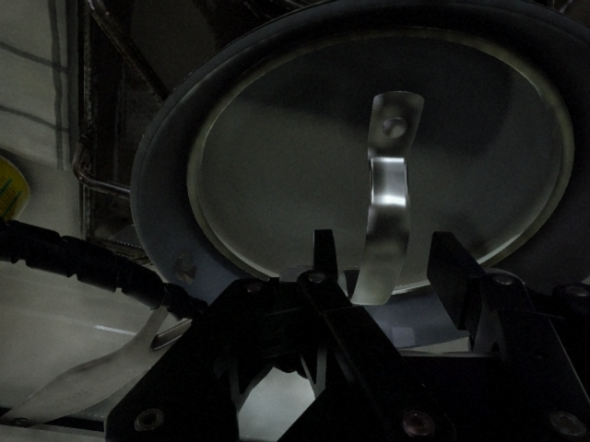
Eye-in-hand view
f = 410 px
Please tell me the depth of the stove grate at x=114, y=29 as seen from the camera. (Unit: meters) 0.156
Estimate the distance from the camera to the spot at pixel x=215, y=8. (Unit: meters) 0.202
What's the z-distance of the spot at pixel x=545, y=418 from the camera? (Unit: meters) 0.070
